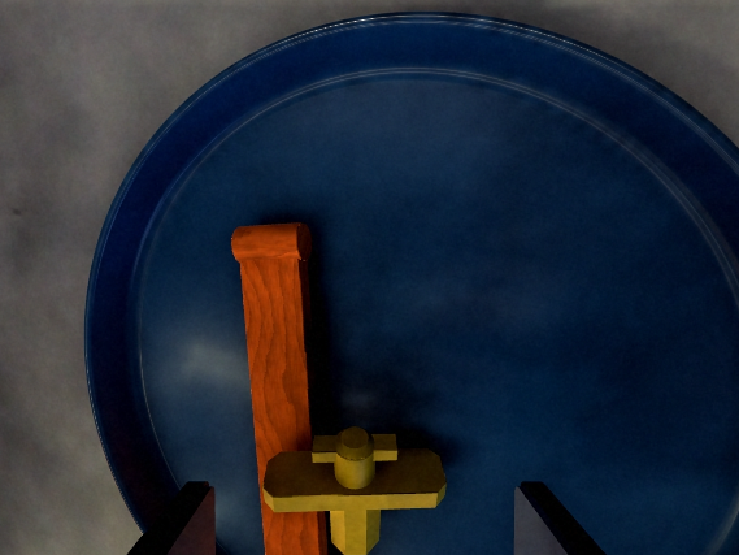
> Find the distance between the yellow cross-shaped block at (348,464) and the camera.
12.5 cm.
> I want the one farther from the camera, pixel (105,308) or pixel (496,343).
Pixel (105,308).
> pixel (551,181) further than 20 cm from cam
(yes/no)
No.
